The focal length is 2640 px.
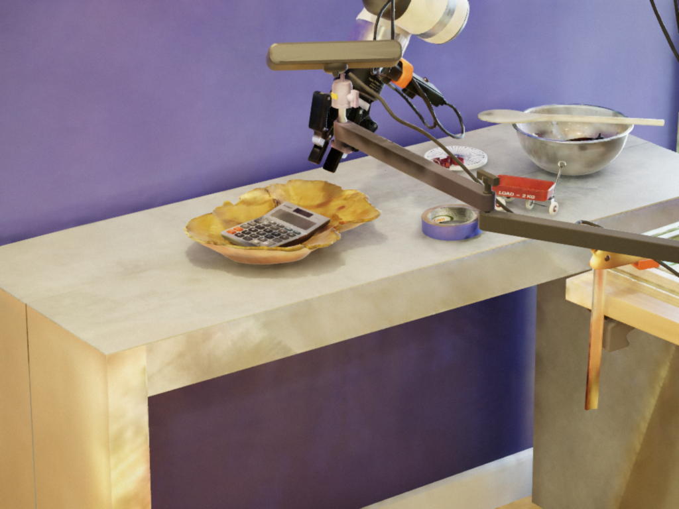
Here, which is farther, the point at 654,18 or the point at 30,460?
the point at 654,18

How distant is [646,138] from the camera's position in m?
4.809

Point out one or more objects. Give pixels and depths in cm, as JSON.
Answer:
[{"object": "long wooden spoon", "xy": [533, 117], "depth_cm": 429.5}, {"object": "leaf-shaped bowl", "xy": [300, 194], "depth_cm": 410.7}, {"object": "blue tape roll", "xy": [451, 234], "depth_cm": 400.6}, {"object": "red wagon", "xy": [520, 191], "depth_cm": 411.0}]

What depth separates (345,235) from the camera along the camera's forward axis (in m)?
4.037

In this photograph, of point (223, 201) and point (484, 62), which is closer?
point (223, 201)

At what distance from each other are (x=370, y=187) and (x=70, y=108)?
527 mm

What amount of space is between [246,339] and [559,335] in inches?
41.55

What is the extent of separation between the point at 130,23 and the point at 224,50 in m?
0.191

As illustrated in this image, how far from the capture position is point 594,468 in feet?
15.359

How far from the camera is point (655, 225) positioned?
13.730 ft

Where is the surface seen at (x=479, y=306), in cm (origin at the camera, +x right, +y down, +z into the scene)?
(24.7, 9.2, 467.3)

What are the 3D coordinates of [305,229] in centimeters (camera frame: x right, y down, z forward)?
(-5.1, -3.7, 397.9)

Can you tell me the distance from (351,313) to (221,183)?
0.463 metres

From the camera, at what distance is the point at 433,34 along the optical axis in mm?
3938

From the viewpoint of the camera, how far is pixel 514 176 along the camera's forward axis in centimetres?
415.7

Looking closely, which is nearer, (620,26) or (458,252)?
(458,252)

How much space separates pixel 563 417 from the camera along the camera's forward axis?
4721 mm

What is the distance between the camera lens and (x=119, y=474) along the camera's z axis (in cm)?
369.9
